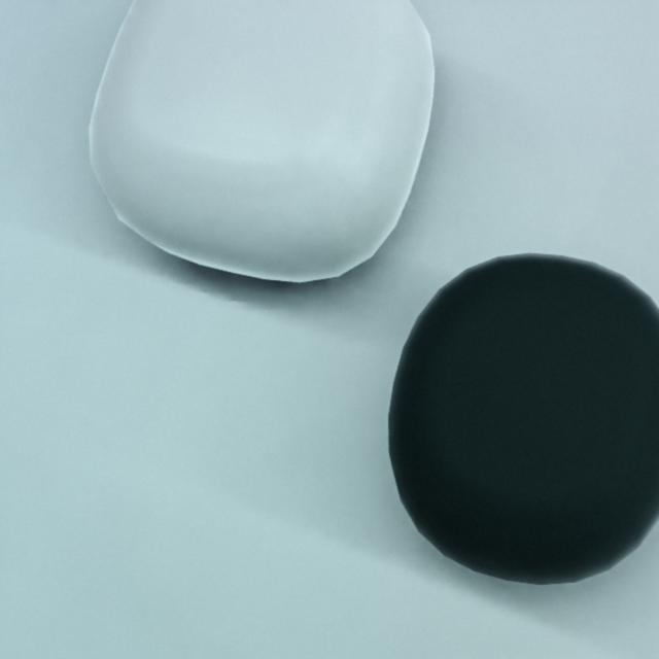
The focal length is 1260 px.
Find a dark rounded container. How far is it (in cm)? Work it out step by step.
Location: (504, 432)
Opposite edges: (523, 253), (523, 582)
Size in the image = 582 − 253 = 329 px
Actual size ≈ 10.7 cm
Distance = focal length × actual size ÷ size in the image = 1260 × 10.7 ÷ 329 = 41.0 cm
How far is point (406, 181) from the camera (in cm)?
47.4
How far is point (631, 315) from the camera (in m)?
0.402
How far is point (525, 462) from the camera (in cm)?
39.2
